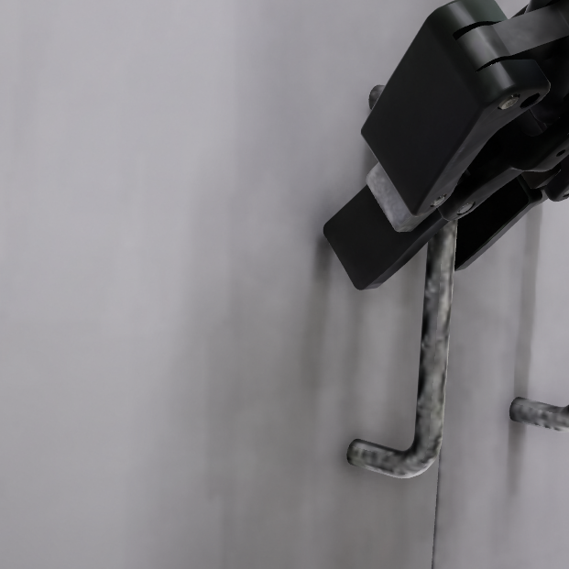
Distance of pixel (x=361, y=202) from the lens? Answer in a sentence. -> Its depth is about 630 mm.
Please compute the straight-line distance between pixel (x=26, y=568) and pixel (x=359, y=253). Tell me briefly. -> Around 127 mm, point to point.
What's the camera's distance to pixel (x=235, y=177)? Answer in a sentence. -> The depth is 612 mm.
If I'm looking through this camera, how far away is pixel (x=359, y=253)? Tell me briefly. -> Depth: 632 mm.
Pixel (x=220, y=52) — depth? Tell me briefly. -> Somewhere near 599 mm.
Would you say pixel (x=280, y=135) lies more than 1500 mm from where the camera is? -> No
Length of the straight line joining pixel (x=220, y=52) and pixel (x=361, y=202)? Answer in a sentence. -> I'd say 61 mm.
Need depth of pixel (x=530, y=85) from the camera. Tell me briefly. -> Depth: 549 mm.
